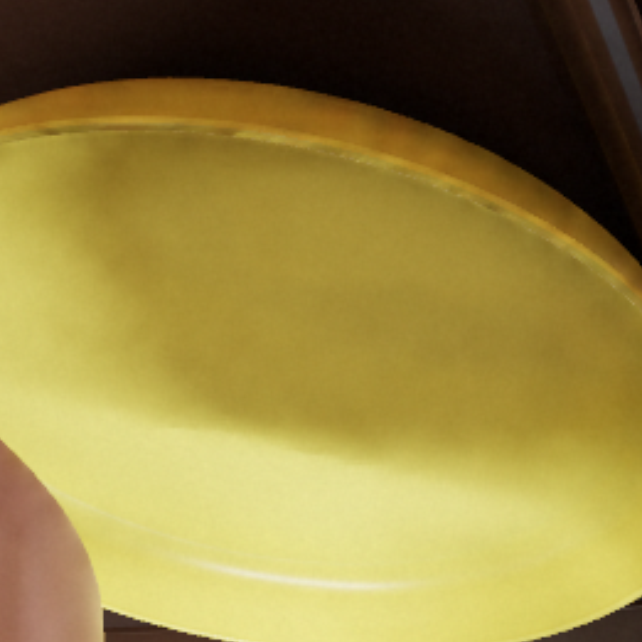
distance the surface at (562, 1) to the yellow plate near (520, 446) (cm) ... 12
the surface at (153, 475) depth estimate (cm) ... 31
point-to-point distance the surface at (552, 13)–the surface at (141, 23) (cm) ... 6
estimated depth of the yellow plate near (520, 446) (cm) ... 28
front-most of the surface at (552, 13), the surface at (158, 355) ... surface at (552, 13)
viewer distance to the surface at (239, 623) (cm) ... 33
